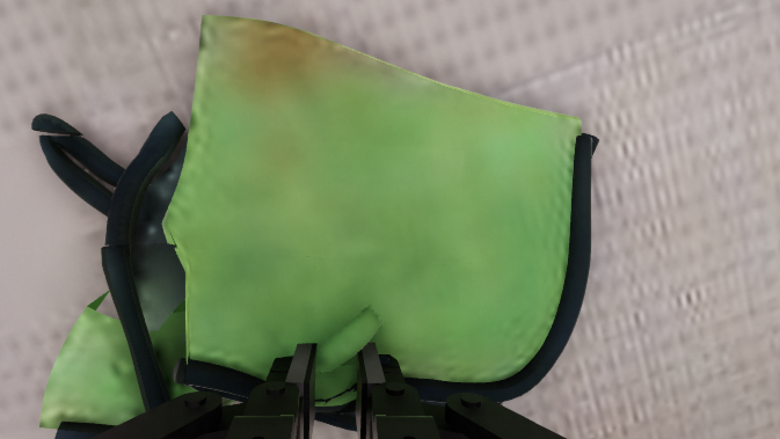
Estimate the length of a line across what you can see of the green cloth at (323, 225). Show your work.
Actual size ≈ 16.7 cm
Edge pixels: (106, 231), (590, 218)
Apparent size = √((590 - 106)² + (231 - 218)²) = 484 px
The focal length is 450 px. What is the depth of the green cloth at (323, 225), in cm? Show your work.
Distance from the camera = focal length · actual size / apparent size = 450 · 16.7 / 484 = 15.5 cm
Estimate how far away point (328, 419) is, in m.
0.169
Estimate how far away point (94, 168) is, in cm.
15.6
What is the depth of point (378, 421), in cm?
9.1
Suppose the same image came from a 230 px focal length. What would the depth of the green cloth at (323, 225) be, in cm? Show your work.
Distance from the camera = focal length · actual size / apparent size = 230 · 16.7 / 484 = 7.9 cm
